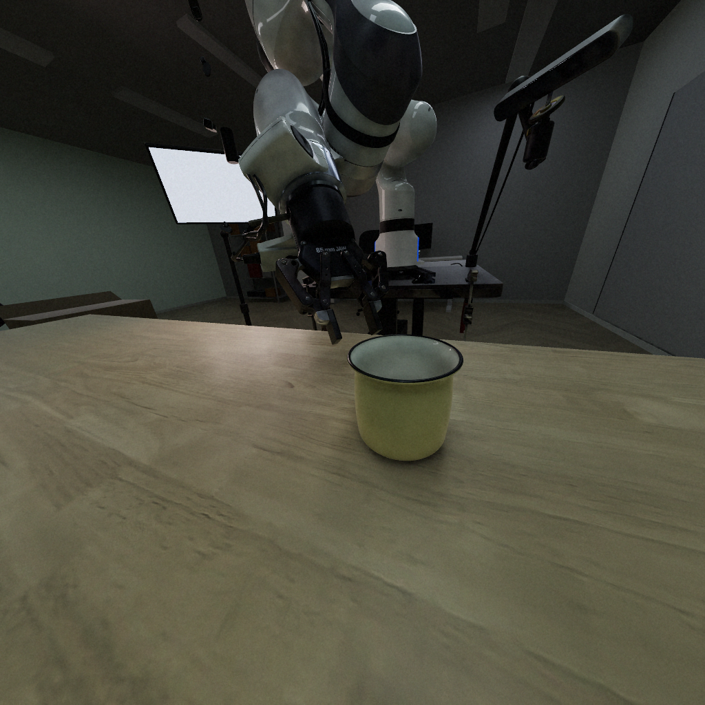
### Work out how far the yellow cup at <387, 380> is from the camera's viewpoint.
Approximately 15.6 centimeters.

### What depth does the camera see the light stand at <234, 271> at?
Approximately 93.5 centimeters.

### What's the distance between the light stand at <234, 271> and the yellow cup at <387, 380>?
Approximately 99.8 centimeters.

### Is the point at <496, 177> in excess of 100 centimeters from the lens?
No.

### Please verify whether the lens is less than 20 centimeters from the point at <238, 434>.
No.

### how far away is the point at <50, 345> from the point at <351, 65>
Approximately 90.5 centimeters.

